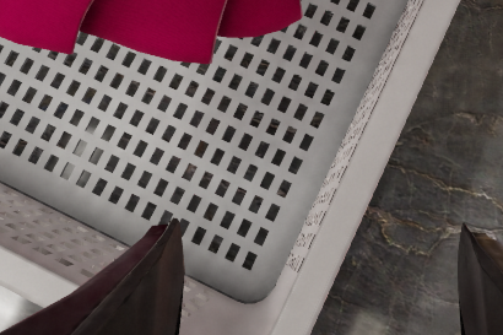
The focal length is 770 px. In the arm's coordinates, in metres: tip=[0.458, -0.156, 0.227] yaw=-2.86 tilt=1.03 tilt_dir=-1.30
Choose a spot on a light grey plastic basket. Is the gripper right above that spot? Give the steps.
Light grey plastic basket: at (253, 311)
Spot straight below the gripper: (320, 247)
Error right in the image ≈ -0.033 m
Error up in the image ≈ -0.028 m
Image right, in the arm's axes = (cos(yaw), sin(yaw)) = (cos(-2.86), sin(-2.86)) = (-0.961, -0.278)
Image up, in the arm's axes = (-sin(yaw), cos(yaw)) = (0.278, -0.961)
Move = error right · image right + error up · image up = -0.033 · (-0.961, -0.278) + (-0.028) · (0.278, -0.961) = (0.024, 0.036) m
Target = tip + move = (0.458, -0.156) + (0.024, 0.036) = (0.482, -0.120) m
Length of the move = √(0.024² + 0.036²) = 0.043 m
Lined up (within 0.02 m)? 0.043 ≥ 0.02, so no
